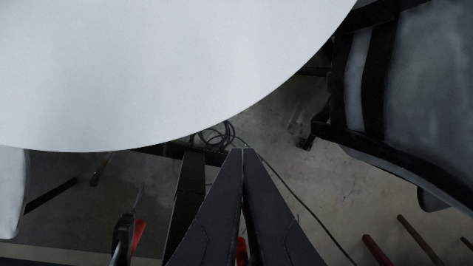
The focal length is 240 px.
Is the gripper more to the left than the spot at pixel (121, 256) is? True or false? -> false
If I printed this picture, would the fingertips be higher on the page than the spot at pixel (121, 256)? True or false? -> true
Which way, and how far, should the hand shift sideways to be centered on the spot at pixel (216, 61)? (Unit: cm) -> left 3.0 cm
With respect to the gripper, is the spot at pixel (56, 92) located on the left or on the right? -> left
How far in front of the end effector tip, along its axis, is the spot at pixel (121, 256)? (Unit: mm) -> 67 mm
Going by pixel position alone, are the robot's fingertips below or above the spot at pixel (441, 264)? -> above
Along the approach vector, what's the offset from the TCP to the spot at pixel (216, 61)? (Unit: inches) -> 10.1 in
